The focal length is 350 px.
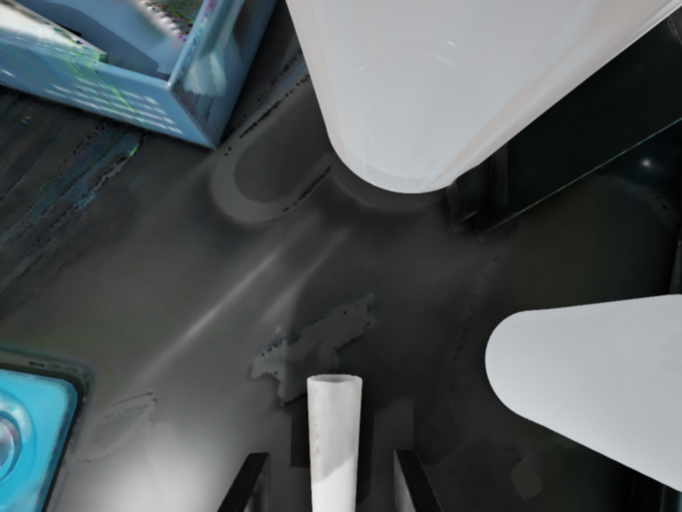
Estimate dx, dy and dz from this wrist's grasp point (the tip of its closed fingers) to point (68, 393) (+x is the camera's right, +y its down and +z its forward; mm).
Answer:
(-89, -20, 17)

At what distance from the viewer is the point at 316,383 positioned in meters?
0.11

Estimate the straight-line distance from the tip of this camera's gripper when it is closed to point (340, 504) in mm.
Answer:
6

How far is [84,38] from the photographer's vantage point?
0.12 m

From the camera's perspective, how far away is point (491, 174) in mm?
119

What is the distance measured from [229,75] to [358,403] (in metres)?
0.12

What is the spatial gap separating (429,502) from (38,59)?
162mm

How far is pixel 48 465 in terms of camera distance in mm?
114

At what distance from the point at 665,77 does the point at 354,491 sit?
16.1cm

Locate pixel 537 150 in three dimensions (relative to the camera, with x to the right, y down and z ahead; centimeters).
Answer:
(6.0, -3.2, 10.8)

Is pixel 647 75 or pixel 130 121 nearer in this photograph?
pixel 647 75

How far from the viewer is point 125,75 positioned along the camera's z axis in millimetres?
102

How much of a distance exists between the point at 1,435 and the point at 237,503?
0.10m

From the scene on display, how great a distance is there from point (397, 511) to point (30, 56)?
0.17 metres

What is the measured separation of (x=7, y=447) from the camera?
0.379 feet

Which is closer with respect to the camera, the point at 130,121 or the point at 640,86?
the point at 640,86

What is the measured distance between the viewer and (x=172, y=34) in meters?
0.12

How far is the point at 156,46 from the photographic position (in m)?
0.12

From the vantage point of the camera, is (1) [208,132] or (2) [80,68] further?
(1) [208,132]

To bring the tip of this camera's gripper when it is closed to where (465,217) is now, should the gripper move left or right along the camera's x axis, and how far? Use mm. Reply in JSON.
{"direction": "right", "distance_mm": 47}

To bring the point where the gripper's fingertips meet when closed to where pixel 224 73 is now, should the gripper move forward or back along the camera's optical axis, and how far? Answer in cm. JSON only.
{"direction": "forward", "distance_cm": 2.4}

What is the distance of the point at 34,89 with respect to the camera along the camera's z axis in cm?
13.5

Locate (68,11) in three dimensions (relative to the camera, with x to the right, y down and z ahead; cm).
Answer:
(-9.6, -8.6, 12.4)

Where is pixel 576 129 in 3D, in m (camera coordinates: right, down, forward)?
(0.073, -0.039, 0.109)

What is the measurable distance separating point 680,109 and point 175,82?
0.504ft
